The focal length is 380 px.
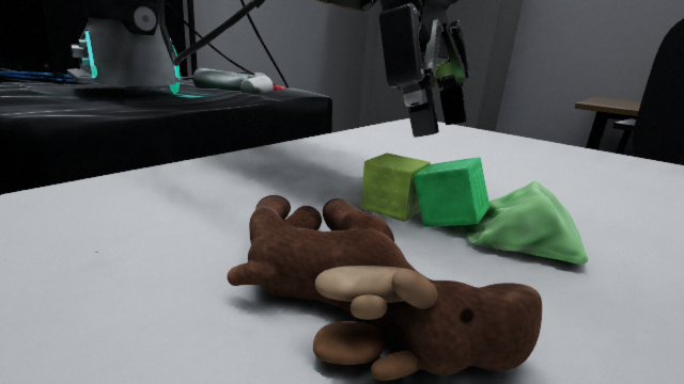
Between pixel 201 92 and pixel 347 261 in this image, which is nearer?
pixel 347 261

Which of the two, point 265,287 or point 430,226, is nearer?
point 265,287

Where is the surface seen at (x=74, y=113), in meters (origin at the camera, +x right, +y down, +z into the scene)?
(-0.375, -0.110, 0.534)

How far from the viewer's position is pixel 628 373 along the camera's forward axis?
0.22 m

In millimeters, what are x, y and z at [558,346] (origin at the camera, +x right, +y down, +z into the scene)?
(135, 96, 238)

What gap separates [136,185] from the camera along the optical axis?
0.44 metres

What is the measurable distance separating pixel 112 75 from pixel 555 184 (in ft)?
2.41

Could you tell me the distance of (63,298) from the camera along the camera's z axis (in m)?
0.25

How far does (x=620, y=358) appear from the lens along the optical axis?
23.1 centimetres

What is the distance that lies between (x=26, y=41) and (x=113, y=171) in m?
1.24

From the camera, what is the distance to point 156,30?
679mm

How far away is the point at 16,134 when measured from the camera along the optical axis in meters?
0.46

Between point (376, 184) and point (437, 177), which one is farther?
point (376, 184)

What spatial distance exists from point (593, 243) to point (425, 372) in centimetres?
26.9

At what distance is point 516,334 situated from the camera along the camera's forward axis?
0.19 meters

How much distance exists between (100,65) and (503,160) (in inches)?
28.03

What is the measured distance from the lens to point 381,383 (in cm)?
20.1

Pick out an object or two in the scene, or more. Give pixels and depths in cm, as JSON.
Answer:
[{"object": "green triangular wedge", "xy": [531, 230], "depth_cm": 32.4}, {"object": "brown toy", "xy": [456, 319], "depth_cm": 18.8}, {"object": "yellow green cube", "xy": [388, 195], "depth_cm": 39.8}]
